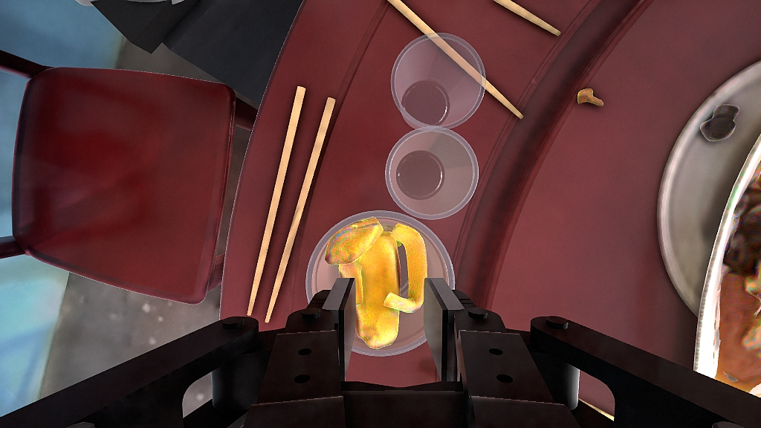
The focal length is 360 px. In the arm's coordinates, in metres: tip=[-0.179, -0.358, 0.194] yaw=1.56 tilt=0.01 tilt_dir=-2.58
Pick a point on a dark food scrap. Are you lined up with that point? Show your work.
Dark food scrap: pixel (724, 123)
Spot straight below the gripper: (386, 238)
Gap right in the image ≈ 0.277 m
Gap up in the image ≈ 0.095 m
Image right, in the arm's axes = (cos(yaw), sin(yaw)) = (cos(1.56), sin(1.56)) = (0.011, 1.000)
Image up, in the arm's axes = (-sin(yaw), cos(yaw)) = (-1.000, 0.011)
Move = gap right × image right + gap up × image up = 0.277 × (0.011, 1.000) + 0.095 × (-1.000, 0.011) = (-0.092, 0.278) m
Target = tip + move = (-0.179, -0.358) + (-0.092, 0.278) = (-0.271, -0.080) m
Distance to move = √((-0.092)² + 0.278²) = 0.293 m
Lined up (within 0.02 m)? 0.293 ≥ 0.02, so no
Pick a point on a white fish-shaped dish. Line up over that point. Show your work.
White fish-shaped dish: pixel (702, 360)
Spot straight below the gripper: (386, 238)
Gap right in the image ≈ 0.254 m
Gap up in the image ≈ -0.095 m
Image right, in the arm's axes = (cos(yaw), sin(yaw)) = (cos(1.56), sin(1.56)) = (0.011, 1.000)
Image up, in the arm's axes = (-sin(yaw), cos(yaw)) = (-1.000, 0.011)
Move = gap right × image right + gap up × image up = 0.254 × (0.011, 1.000) + (-0.095) × (-1.000, 0.011) = (0.098, 0.253) m
Target = tip + move = (-0.179, -0.358) + (0.098, 0.253) = (-0.081, -0.105) m
Distance to move = √(0.098² + 0.253²) = 0.271 m
Lined up to begin with (within 0.02 m)? 0.271 ≥ 0.02, so no
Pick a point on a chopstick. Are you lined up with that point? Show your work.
Chopstick: pixel (257, 280)
Spot straight below the gripper: (386, 238)
Gap right in the image ≈ -0.124 m
Gap up in the image ≈ -0.049 m
Image right, in the arm's axes = (cos(yaw), sin(yaw)) = (cos(1.56), sin(1.56)) = (0.011, 1.000)
Image up, in the arm's axes = (-sin(yaw), cos(yaw)) = (-1.000, 0.011)
Move = gap right × image right + gap up × image up = -0.124 × (0.011, 1.000) + (-0.049) × (-1.000, 0.011) = (0.048, -0.125) m
Target = tip + move = (-0.179, -0.358) + (0.048, -0.125) = (-0.131, -0.483) m
Distance to move = √(0.048² + (-0.125)²) = 0.134 m
Lined up (within 0.02 m)? 0.134 ≥ 0.02, so no
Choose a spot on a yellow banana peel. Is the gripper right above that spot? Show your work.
Yellow banana peel: pixel (366, 261)
Spot straight below the gripper: (386, 238)
Gap right in the image ≈ -0.018 m
Gap up in the image ≈ -0.025 m
Image right, in the arm's axes = (cos(yaw), sin(yaw)) = (cos(1.56), sin(1.56)) = (0.011, 1.000)
Image up, in the arm's axes = (-sin(yaw), cos(yaw)) = (-1.000, 0.011)
Move = gap right × image right + gap up × image up = -0.018 × (0.011, 1.000) + (-0.025) × (-1.000, 0.011) = (0.025, -0.018) m
Target = tip + move = (-0.179, -0.358) + (0.025, -0.018) = (-0.154, -0.376) m
Distance to move = √(0.025² + (-0.018)²) = 0.031 m
Lined up (within 0.02 m)? 0.031 ≥ 0.02, so no
